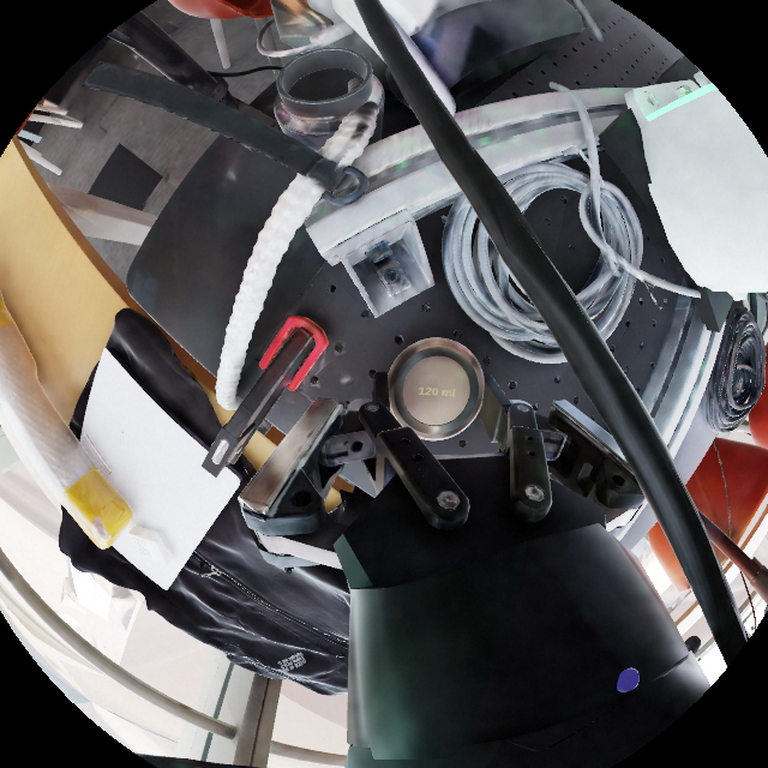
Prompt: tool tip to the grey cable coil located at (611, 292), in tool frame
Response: 11.8 centimeters right; 6.2 centimeters up; 0.5 centimeters forward

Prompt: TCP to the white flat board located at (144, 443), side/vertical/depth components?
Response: 26.9 centimeters left; 8.4 centimeters down; 3.9 centimeters forward

